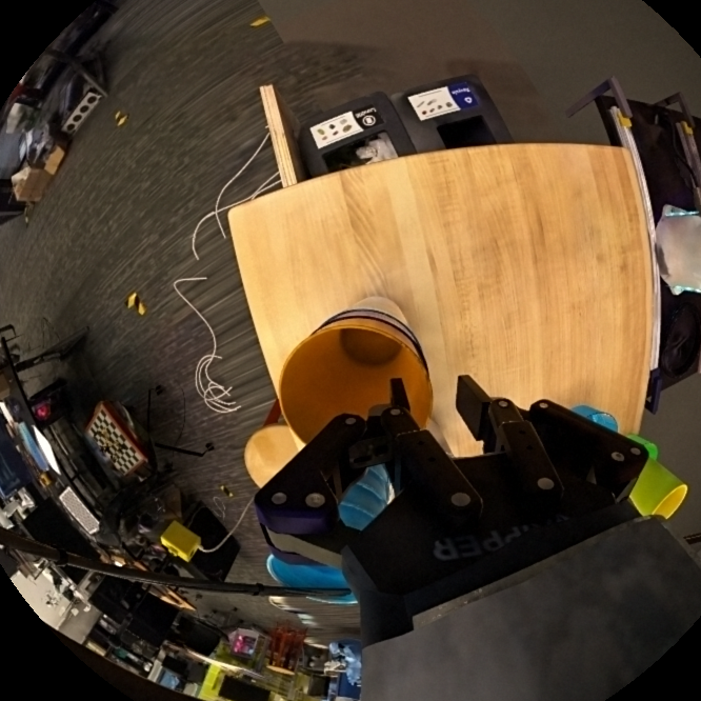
how about the point at [306, 441], is it farther than 40 centimetres from the camera
No
does the point at [479, 221] sit closer to the lens than the point at [207, 232] does
Yes
how far apart the point at [207, 232] and the point at [383, 116]
Measure in cm. Tell me briefly.
About 103.4 centimetres.
Does the gap between the lens and the point at [537, 343] exceed 10 centimetres?
Yes
Please tell me the depth of the point at [539, 175] as seen from the camera. Measure in cm. Tell me briefly.
Depth: 27.1 centimetres.
